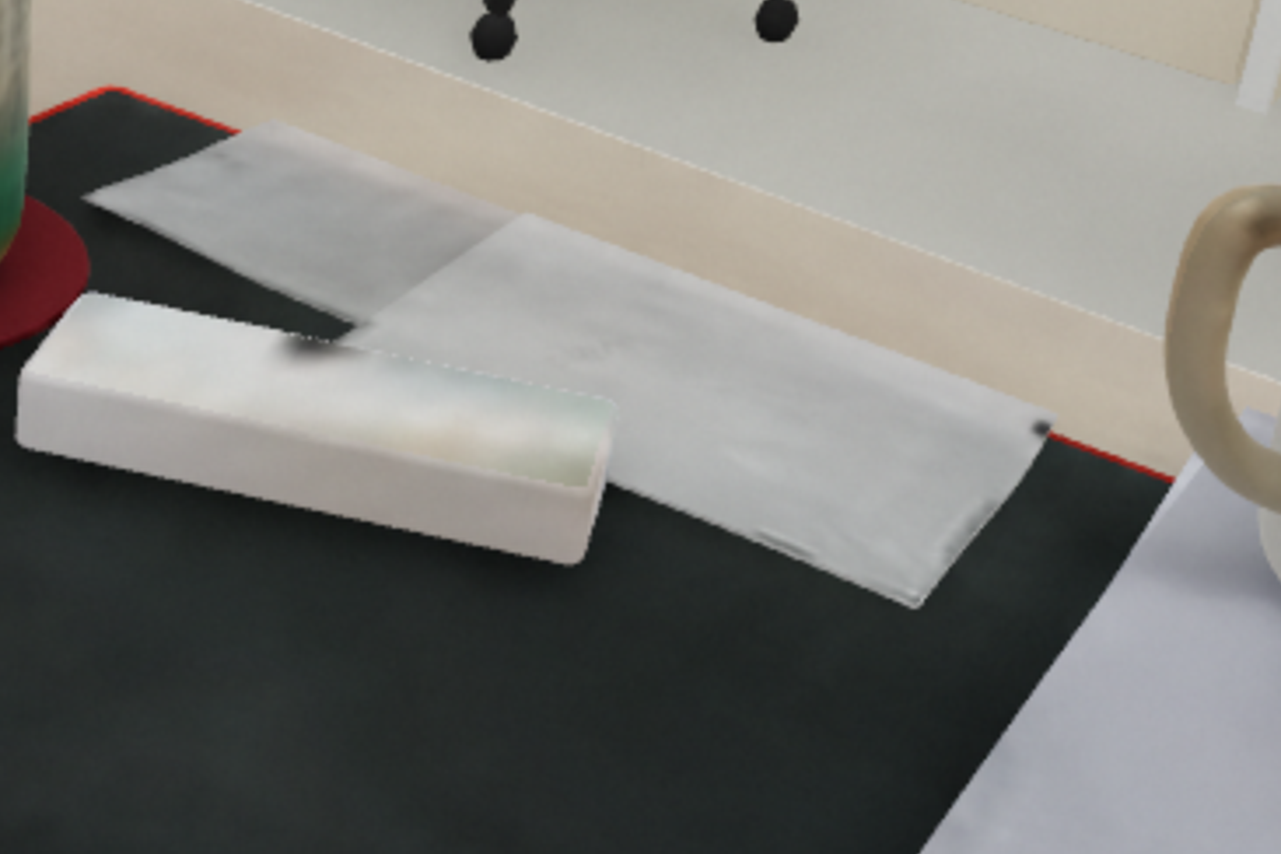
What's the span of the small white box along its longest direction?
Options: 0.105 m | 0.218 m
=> 0.105 m
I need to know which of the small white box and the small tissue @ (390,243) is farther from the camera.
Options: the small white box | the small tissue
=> the small tissue
